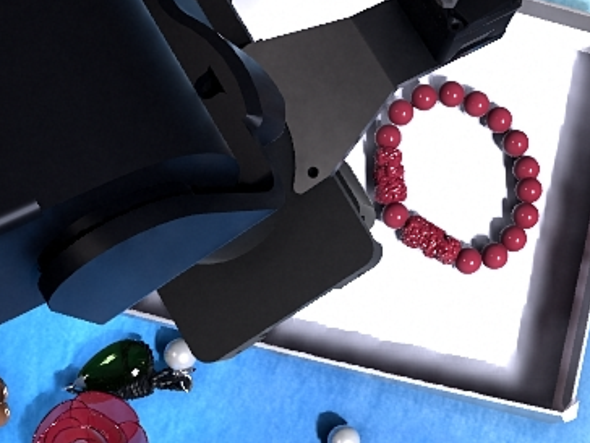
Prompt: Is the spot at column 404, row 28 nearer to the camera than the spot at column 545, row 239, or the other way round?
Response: the spot at column 404, row 28

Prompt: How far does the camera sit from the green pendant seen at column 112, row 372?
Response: 37.9 cm

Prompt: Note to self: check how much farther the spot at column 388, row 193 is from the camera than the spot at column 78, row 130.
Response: 22.0 cm

